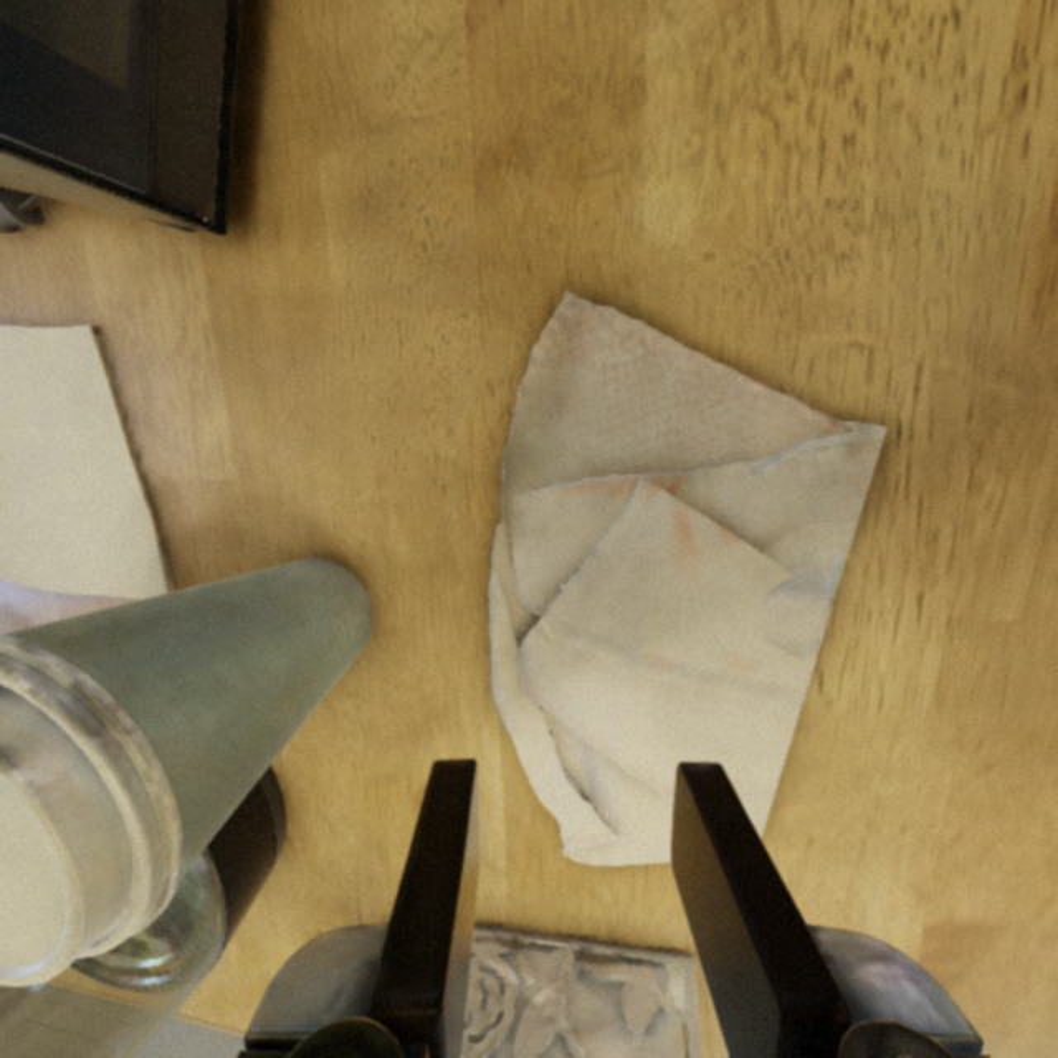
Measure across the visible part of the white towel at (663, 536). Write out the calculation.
Physical size ≈ 23.5 cm
Opposite edges: (566, 856), (717, 362)
Size in the image = sqrt((717 - 566)^2 + (856 - 362)^2) = 517 px
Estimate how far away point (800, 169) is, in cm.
17.8
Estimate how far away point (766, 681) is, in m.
0.213
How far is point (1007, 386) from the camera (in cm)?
17.9
